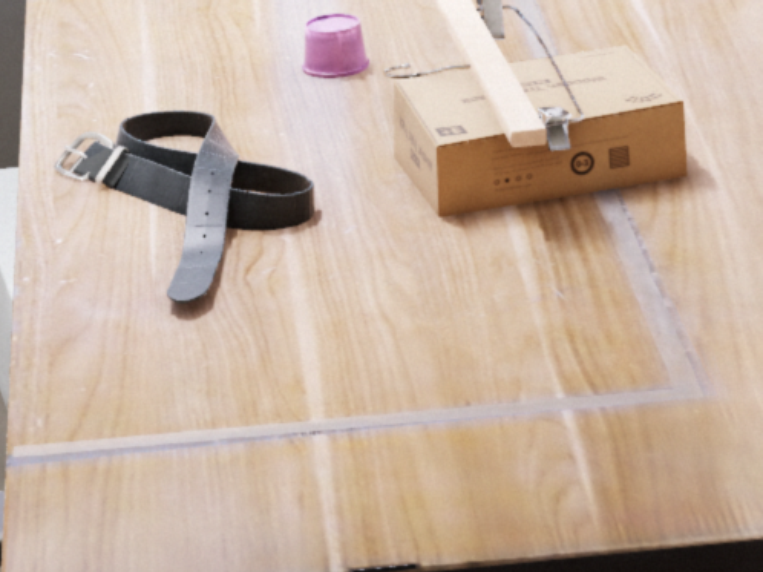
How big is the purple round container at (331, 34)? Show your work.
Actual span ~ 5.2 cm
Edges: (305, 46), (364, 46)
Apparent span = 364 - 305 = 59 px
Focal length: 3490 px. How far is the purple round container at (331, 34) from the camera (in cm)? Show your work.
Depth = focal length * actual span / apparent span = 3490 * 5.2 / 59 = 307.6 cm
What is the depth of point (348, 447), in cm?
241.7
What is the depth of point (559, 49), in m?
3.096
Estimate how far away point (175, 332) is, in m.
2.622
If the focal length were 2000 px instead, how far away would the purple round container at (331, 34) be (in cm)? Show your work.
Depth = focal length * actual span / apparent span = 2000 * 5.2 / 59 = 176.3 cm
